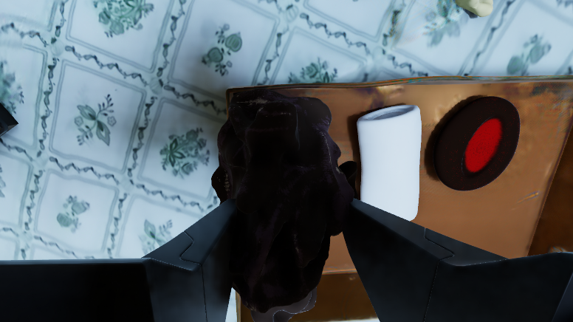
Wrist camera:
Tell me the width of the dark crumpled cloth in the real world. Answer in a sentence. The physical width of the dark crumpled cloth comes out to 0.04 metres.
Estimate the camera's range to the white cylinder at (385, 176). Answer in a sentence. The photo places the white cylinder at (385, 176) at a depth of 0.25 metres.
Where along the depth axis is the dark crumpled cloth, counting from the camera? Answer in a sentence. The camera sees the dark crumpled cloth at a depth of 0.09 metres.
